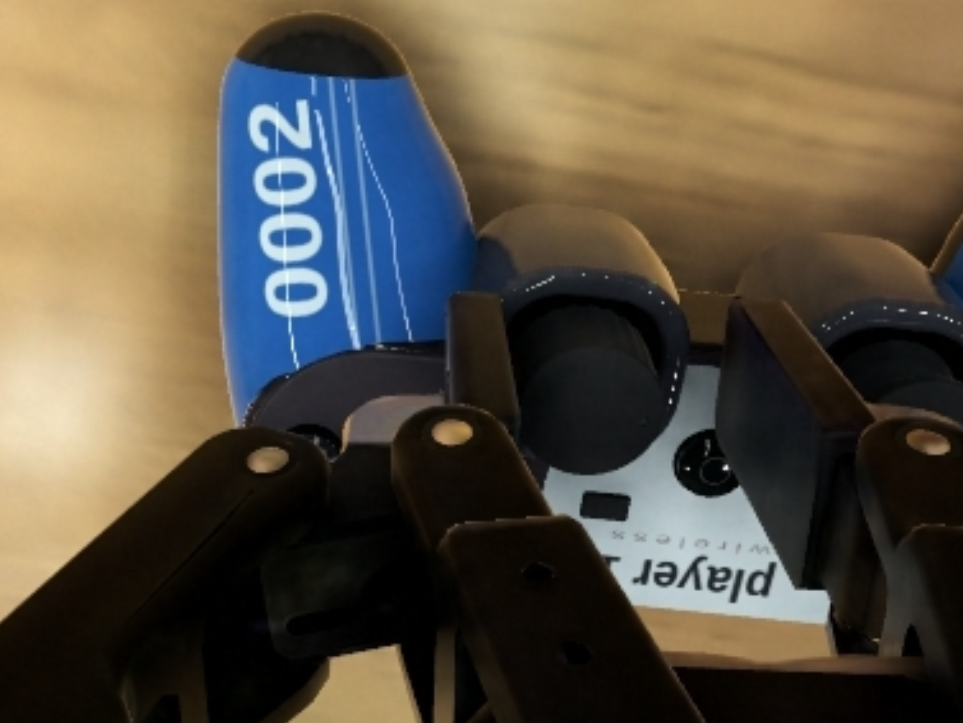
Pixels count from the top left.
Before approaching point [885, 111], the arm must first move 5 centimeters to the right and 2 centimeters up.
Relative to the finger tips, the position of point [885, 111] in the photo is higher.
